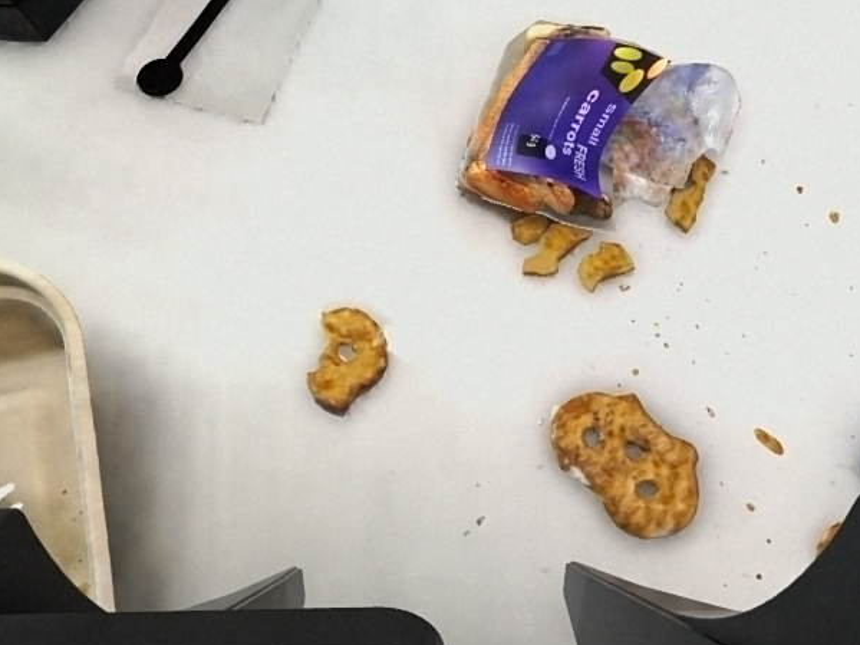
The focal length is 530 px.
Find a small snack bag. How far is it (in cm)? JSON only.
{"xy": [575, 125], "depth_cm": 20.8}
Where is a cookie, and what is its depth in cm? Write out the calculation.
Position in the image: (636, 516)
Edges: (594, 493), (663, 428)
Span in the image = √((663 - 594)² + (493 - 428)²) = 95 px
Actual span ≈ 3.7 cm
Distance from the camera = focal length × actual span / span in the image = 530 × 3.7 / 95 = 20.6 cm
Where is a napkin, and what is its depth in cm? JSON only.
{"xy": [241, 39], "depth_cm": 27.4}
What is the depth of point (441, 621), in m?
0.195
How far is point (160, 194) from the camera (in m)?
0.249
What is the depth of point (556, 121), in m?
0.210
